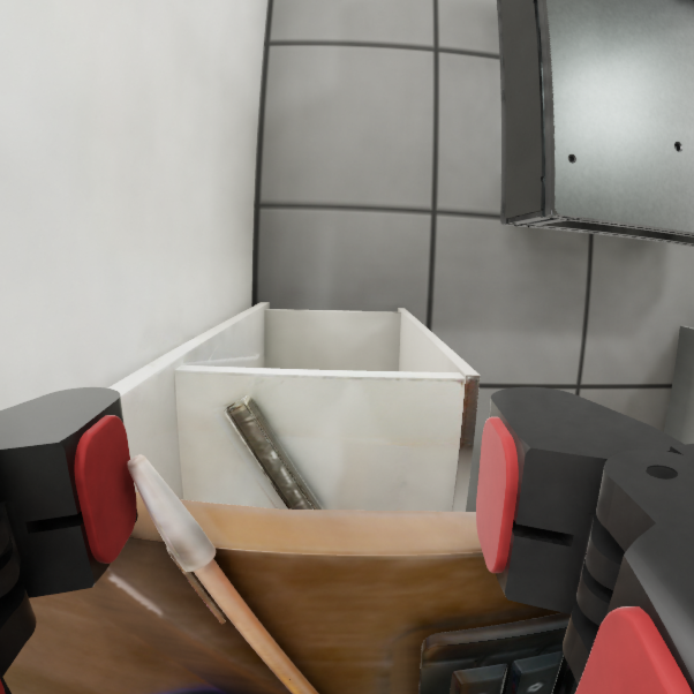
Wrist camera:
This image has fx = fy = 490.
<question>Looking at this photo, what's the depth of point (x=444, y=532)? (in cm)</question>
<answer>14.5</answer>
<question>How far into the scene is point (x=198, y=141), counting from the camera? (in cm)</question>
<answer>49.4</answer>
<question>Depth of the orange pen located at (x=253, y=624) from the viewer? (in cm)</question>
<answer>12.8</answer>
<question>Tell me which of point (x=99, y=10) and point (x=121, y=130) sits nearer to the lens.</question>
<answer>point (x=99, y=10)</answer>
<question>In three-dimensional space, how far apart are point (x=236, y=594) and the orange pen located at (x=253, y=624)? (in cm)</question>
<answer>1.1</answer>
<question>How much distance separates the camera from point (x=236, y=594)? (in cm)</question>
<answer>12.8</answer>
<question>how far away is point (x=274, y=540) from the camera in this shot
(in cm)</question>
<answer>13.9</answer>
